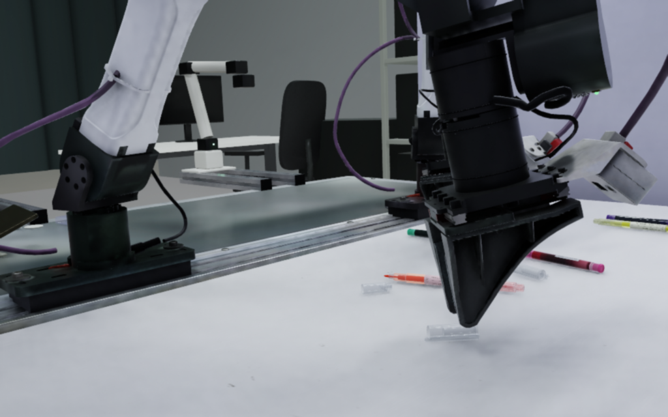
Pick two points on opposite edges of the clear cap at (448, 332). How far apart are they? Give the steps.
Real size: about 4.1 cm
Edges: (427, 333), (478, 331)
Apparent size = sqrt((478 - 427)^2 + (333 - 331)^2) = 51 px
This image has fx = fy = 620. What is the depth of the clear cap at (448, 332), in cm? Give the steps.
Depth = focal length * real size / apparent size = 620 * 4.1 / 51 = 49.8 cm
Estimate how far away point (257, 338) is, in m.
0.522
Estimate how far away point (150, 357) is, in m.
0.490
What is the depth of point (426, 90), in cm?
78.5
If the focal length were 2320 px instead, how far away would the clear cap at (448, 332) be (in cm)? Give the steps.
Depth = focal length * real size / apparent size = 2320 * 4.1 / 51 = 186.5 cm
